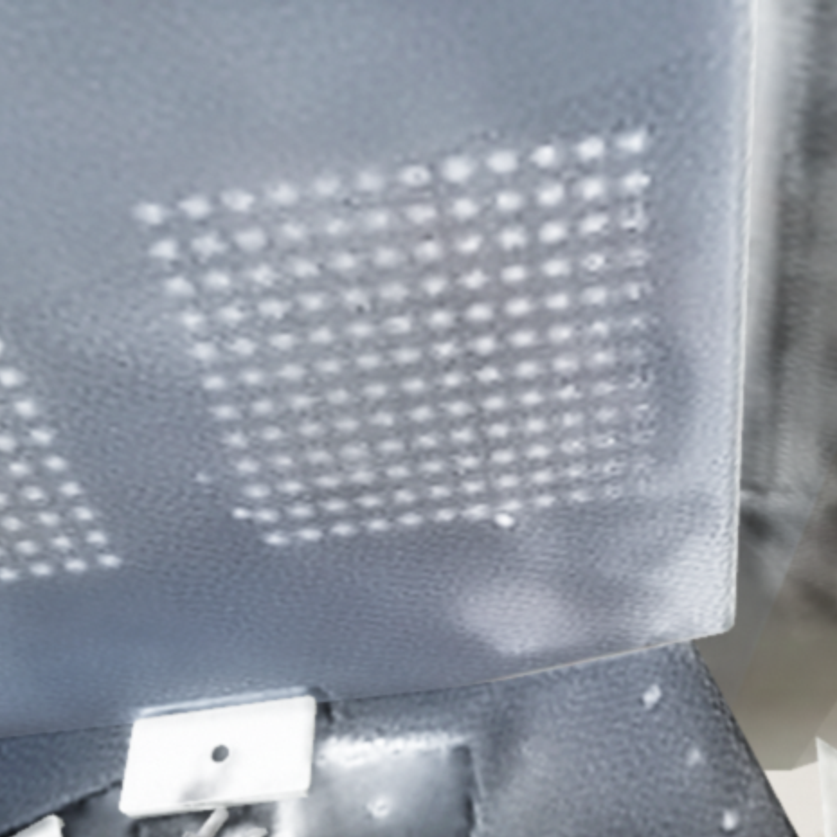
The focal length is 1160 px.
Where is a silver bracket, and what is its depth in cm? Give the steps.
Position in the image: (179, 744)
Endpoints: (126, 769), (312, 745)
Span in the image = √((312 − 126)² + (769 − 745)²) = 188 px
Real span ≈ 3.8 cm
Depth = focal length × real span ÷ span in the image = 1160 × 3.8 ÷ 188 = 23.4 cm
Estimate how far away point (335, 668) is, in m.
0.239
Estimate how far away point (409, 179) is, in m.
0.159
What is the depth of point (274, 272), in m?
0.168
